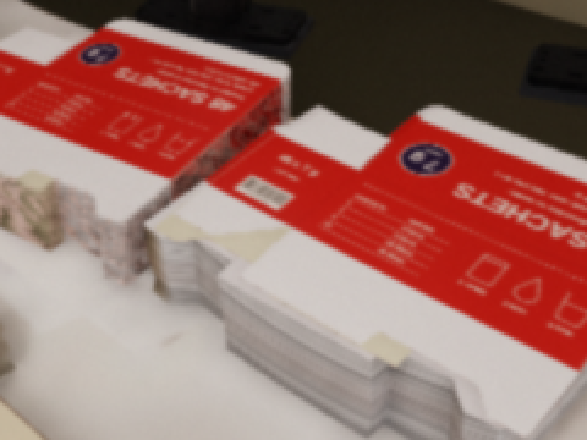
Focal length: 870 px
**Judging from the image, how far is the spot at pixel x=358, y=177 from the spot at pixel x=172, y=289 (centimetres)? Just the number.**
17.3

**Judging from the image, how far is the spot at pixel x=395, y=304 from the spot at pixel x=169, y=116 (centimetres)? Just the number.**
30.4

**Judging from the image, how far is the spot at pixel x=446, y=411 from the spot at pixel x=531, y=338 (centimetres)? Just the number.**
7.2

**Can you tell how far the spot at pixel x=395, y=304 is from the camera (centimetres)? Just the number.**
59.3

**Please tell me the depth of the spot at pixel x=446, y=411 as seen from the camera. (Unit: centimetres) Just the number.**
56.8

